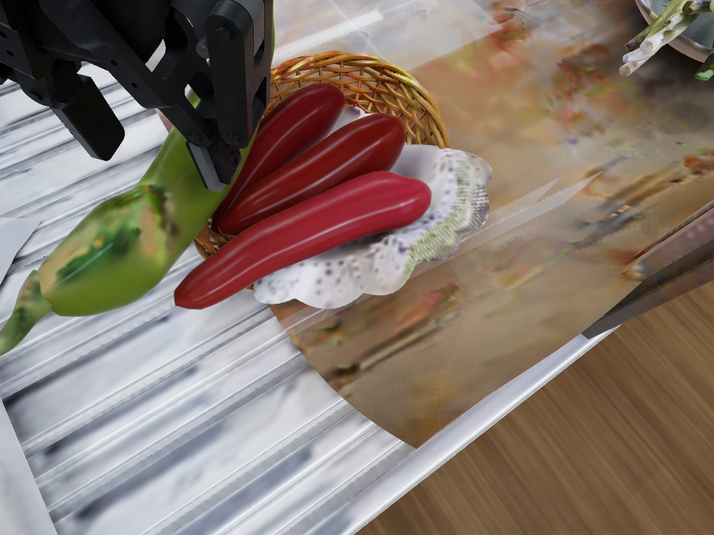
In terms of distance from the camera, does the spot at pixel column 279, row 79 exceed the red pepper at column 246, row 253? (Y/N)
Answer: Y
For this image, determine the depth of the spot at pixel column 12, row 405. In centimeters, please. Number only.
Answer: 25
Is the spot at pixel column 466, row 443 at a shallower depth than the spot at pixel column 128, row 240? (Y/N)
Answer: N
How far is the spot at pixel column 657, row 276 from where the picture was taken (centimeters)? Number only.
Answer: 22
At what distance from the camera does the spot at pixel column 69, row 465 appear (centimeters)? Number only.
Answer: 24
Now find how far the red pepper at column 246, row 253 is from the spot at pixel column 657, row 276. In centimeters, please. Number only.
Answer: 22
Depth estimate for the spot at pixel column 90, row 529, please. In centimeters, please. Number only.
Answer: 23
